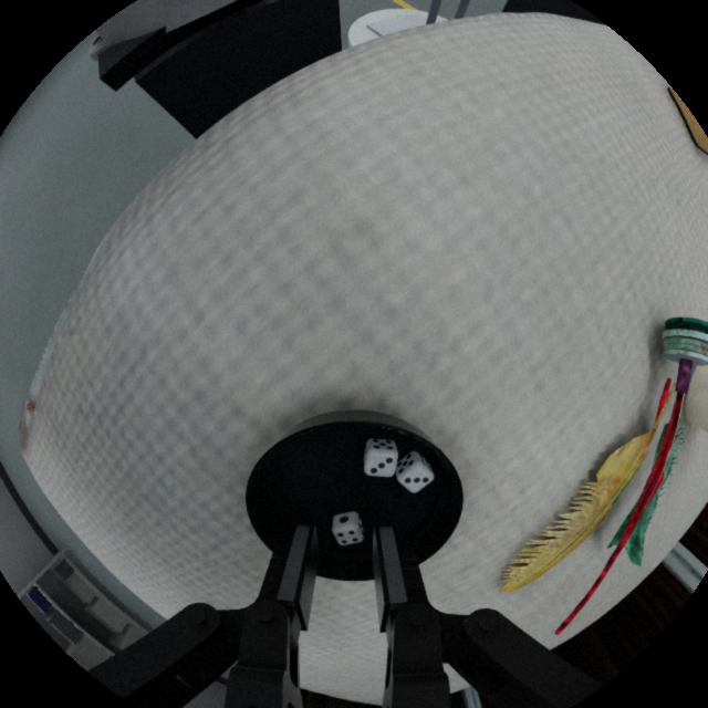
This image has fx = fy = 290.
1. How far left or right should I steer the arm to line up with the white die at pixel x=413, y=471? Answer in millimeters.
24 millimeters to the right
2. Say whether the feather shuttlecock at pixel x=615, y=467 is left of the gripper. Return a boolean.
false
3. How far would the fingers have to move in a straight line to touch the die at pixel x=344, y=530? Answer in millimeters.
11 millimeters
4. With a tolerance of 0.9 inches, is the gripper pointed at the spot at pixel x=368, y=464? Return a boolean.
false
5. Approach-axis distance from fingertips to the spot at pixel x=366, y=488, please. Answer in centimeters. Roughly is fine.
2 centimeters
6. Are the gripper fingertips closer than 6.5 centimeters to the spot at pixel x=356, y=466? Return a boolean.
true
